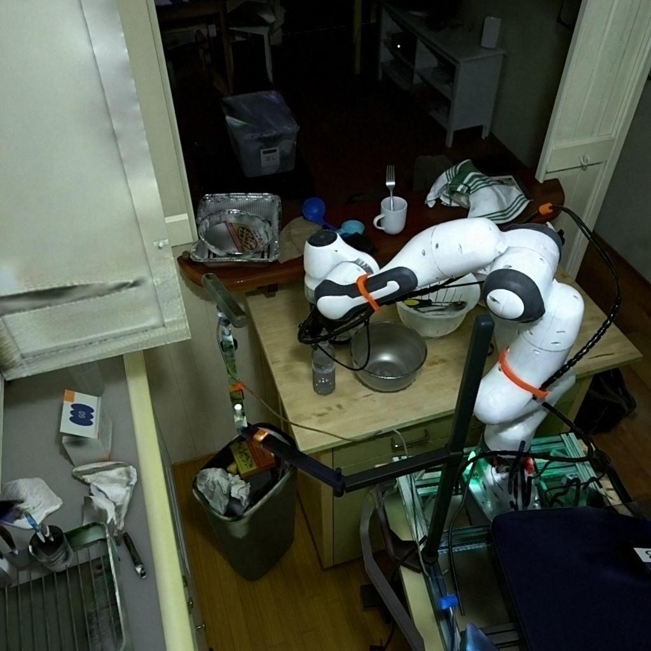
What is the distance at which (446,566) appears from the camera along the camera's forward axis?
1.51 m

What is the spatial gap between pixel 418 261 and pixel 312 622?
155.7 centimetres

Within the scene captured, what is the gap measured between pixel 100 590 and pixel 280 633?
1.00m

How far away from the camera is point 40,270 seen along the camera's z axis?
1.26 meters

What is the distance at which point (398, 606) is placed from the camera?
4.667 feet

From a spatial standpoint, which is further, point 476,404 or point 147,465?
point 147,465

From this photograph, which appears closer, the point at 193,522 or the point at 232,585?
the point at 232,585

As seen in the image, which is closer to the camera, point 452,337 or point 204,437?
point 452,337

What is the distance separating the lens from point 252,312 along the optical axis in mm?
2036

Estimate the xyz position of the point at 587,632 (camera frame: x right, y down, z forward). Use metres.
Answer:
(0.516, 0.607, 1.259)

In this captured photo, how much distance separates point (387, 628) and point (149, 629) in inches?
44.37

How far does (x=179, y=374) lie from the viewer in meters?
2.35

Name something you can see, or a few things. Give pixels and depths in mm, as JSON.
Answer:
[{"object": "round foil pan", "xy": [253, 237], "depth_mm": 2030}, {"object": "clear plastic container", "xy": [262, 142], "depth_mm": 3311}, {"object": "dish rack", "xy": [44, 546], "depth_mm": 1395}, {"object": "green striped towel", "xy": [494, 208], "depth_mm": 2036}]

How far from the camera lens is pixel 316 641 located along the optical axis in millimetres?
2203

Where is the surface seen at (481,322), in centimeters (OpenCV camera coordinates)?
(22.9, -0.4, 93.4)

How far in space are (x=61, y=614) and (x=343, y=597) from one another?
3.875 ft

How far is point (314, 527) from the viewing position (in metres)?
2.27

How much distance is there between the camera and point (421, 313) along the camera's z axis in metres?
1.80
